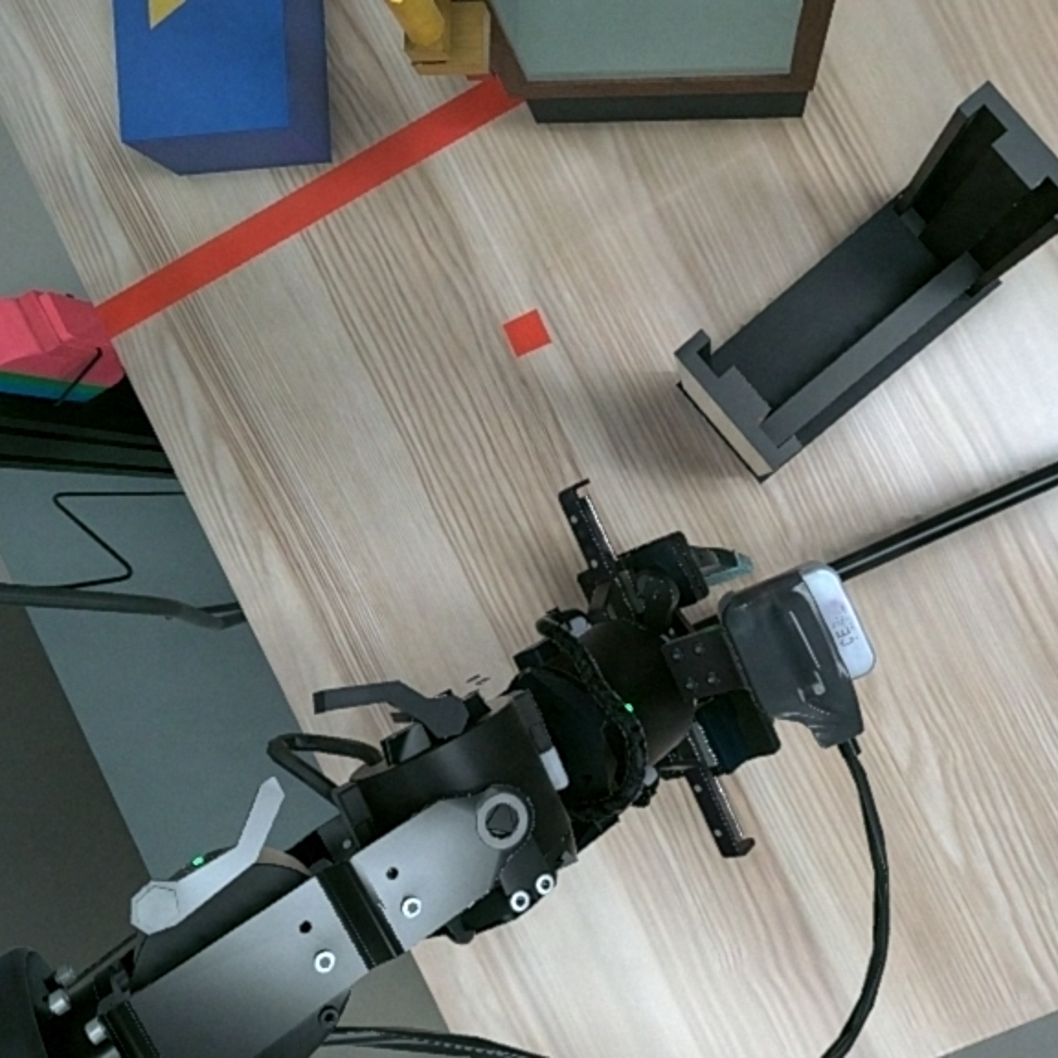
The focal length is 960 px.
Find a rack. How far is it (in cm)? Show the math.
Location: (922, 245)
Edges: (841, 241), (929, 343)
Apparent size = √((929 - 841)² + (343 - 241)²) = 135 px
Physical size ≈ 6.6 cm
Depth = focal length · physical size / apparent size = 960 · 6.6 / 135 = 46.9 cm
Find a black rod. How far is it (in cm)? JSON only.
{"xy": [1000, 504], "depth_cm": 45.4}
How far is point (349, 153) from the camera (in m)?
0.502
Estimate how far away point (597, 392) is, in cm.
49.1
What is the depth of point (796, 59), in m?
0.400
